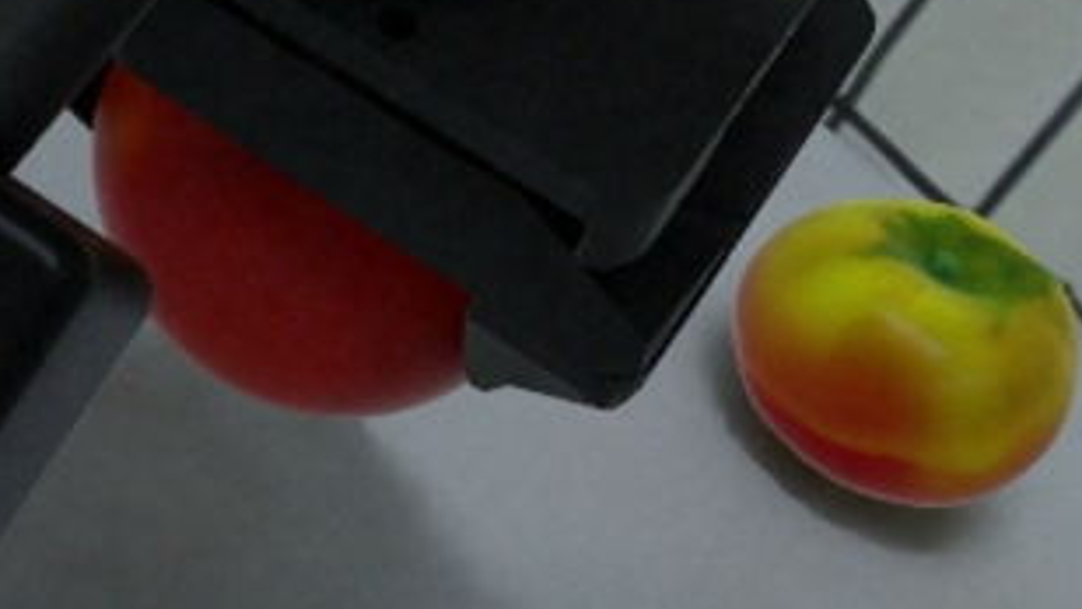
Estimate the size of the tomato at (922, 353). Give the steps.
Actual size: about 7.3 cm
Edges: (736, 353), (1078, 353)
Size in pixels = 1078 - 736 = 342 px
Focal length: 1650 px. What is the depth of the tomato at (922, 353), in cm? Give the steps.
Depth = focal length * actual size / size in pixels = 1650 * 7.3 / 342 = 35.2 cm
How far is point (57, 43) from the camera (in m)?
0.131
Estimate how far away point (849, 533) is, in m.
0.354
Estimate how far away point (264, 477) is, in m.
0.297
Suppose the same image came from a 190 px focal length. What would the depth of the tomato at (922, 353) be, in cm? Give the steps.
Depth = focal length * actual size / size in pixels = 190 * 7.3 / 342 = 4.1 cm
